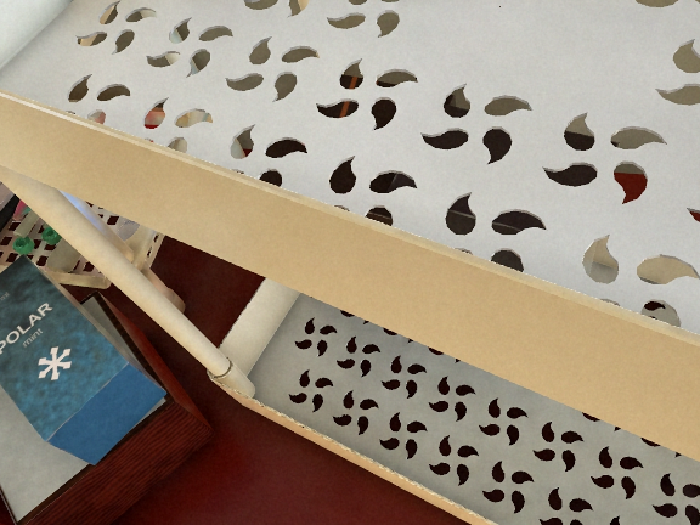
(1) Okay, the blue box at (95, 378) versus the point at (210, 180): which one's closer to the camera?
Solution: The point at (210, 180).
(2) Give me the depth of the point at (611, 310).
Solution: ~91mm.
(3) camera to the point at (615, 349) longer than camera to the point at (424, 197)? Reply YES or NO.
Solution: NO.
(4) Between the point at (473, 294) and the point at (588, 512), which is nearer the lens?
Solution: The point at (473, 294).
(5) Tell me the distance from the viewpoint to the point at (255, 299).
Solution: ~428mm.
